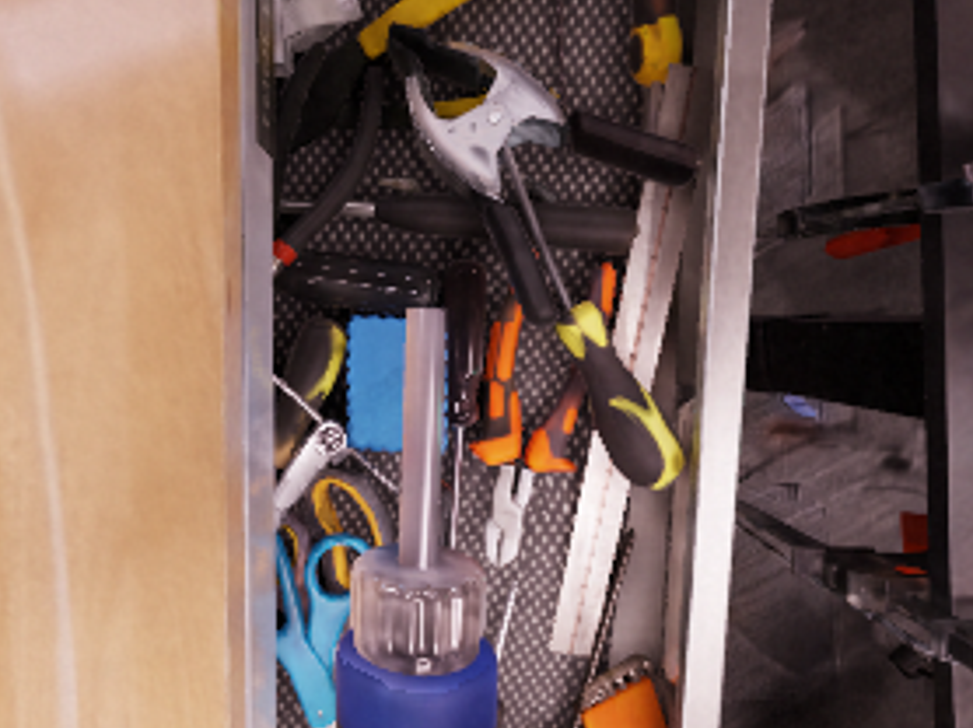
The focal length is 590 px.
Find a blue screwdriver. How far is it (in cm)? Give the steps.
Location: (418, 708)
Opposite edges: (336, 680), (496, 680)
Apparent size = 496 - 336 = 160 px
Real size ≈ 3.1 cm
Distance = focal length × real size / apparent size = 590 × 3.1 / 160 = 11.4 cm
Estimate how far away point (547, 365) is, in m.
0.309
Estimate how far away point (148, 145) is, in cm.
18.3
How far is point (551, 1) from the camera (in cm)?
29.1
